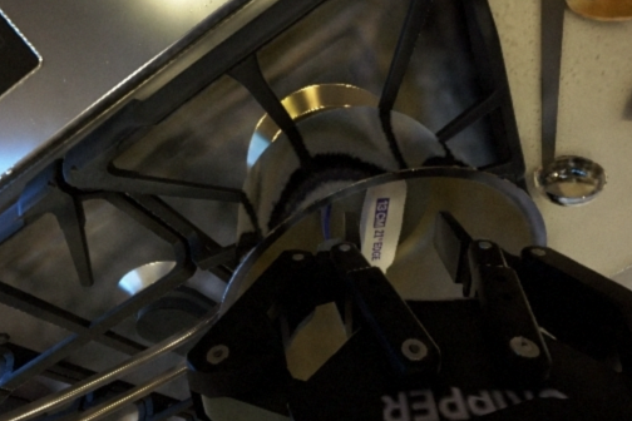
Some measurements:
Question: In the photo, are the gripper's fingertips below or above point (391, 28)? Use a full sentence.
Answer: The gripper's fingertips appear below point (391, 28) in the photo.

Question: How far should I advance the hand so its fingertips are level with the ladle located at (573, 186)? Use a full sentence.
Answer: Projected onto the approach axis, the distance from the fingertips to the ladle comes to 15 cm.

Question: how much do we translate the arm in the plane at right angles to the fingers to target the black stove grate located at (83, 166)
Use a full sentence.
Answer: Aiming the tool tip at the black stove grate located at (83, 166) without moving forward requires 18 cm to the left and 3 cm up.

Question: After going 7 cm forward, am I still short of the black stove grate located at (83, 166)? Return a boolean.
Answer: False

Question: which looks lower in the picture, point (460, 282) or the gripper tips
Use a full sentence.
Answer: In the picture, point (460, 282) appears lower than the gripper tips.

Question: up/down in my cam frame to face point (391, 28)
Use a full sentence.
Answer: In the gripper's camera frame, the direction toward point (391, 28) is up.

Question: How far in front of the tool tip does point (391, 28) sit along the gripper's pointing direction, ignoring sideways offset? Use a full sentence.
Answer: The forward offset of point (391, 28) from the gripper's fingertips along the tool axis is 10 cm.

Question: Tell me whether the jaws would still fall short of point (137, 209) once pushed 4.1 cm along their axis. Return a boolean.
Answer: True

